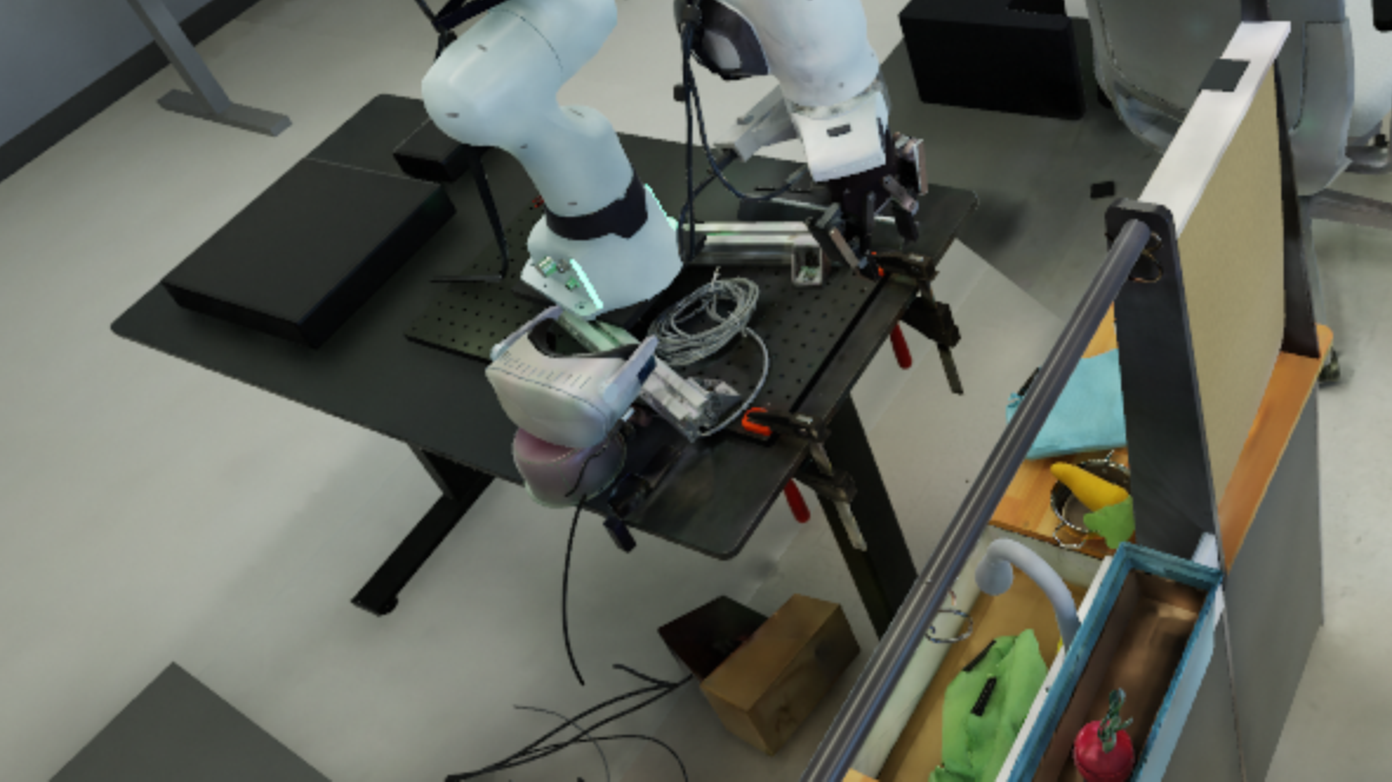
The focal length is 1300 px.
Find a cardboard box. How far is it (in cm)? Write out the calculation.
Pixel: (761, 703)
Opposite edges: (726, 730), (844, 612)
Apparent span = sqrt((844 - 726)^2 + (730 - 612)^2) = 167 px
Actual span ≈ 25.5 cm
Distance = focal length * actual span / apparent span = 1300 * 25.5 / 167 = 198.5 cm
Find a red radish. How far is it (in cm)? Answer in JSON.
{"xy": [1101, 754], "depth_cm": 107.7}
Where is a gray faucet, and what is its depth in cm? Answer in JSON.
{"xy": [997, 571], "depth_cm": 123.3}
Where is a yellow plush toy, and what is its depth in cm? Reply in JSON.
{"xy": [1117, 502], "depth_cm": 139.3}
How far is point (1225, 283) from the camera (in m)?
1.270
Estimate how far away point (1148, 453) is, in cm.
124.4
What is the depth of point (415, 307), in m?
1.804
